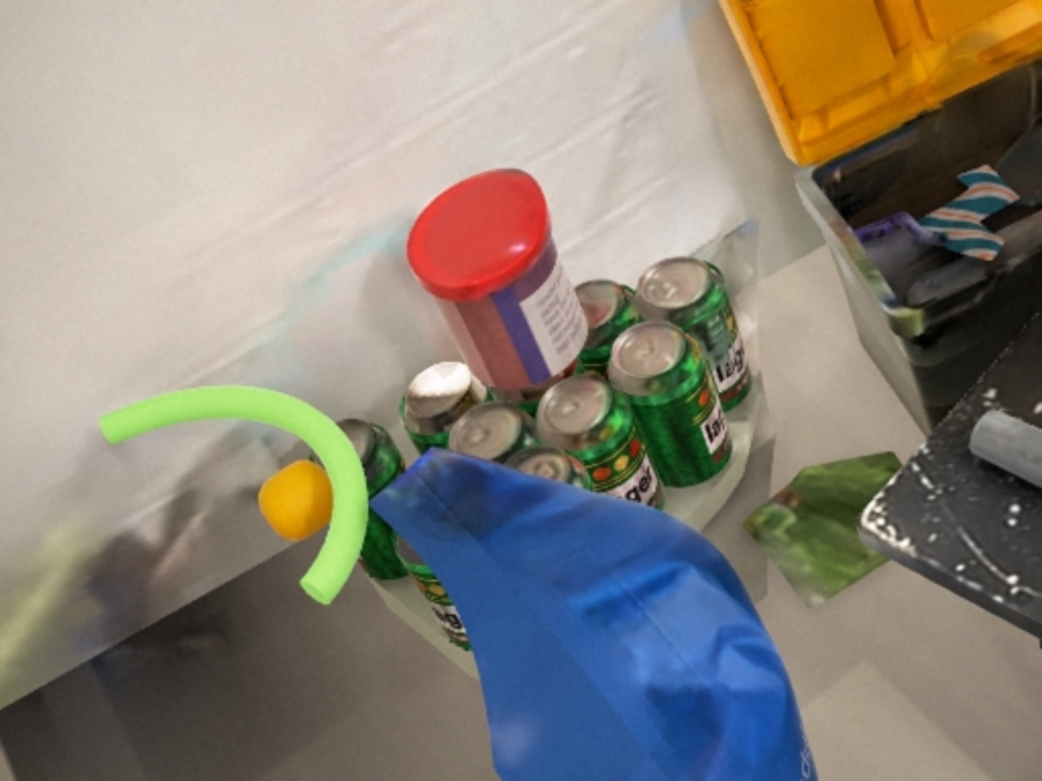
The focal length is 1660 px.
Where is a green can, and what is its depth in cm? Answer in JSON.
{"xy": [678, 417], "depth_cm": 113.4}
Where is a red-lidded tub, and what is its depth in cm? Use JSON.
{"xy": [499, 326], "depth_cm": 109.9}
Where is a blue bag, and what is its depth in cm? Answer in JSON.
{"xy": [566, 603], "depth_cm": 87.9}
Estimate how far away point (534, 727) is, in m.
0.833
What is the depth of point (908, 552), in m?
0.855
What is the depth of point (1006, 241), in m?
1.129
